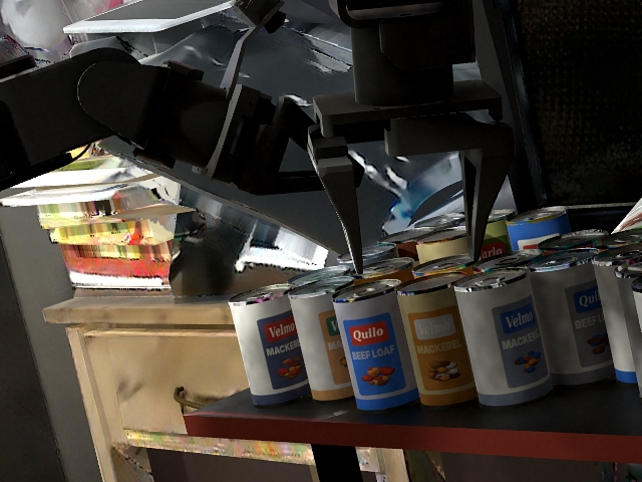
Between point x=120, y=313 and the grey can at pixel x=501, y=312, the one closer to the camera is the grey can at pixel x=501, y=312.
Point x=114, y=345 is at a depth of 173cm.
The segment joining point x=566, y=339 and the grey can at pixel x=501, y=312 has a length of 5cm.
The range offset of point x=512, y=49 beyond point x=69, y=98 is 30cm.
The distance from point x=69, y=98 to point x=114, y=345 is 79cm.
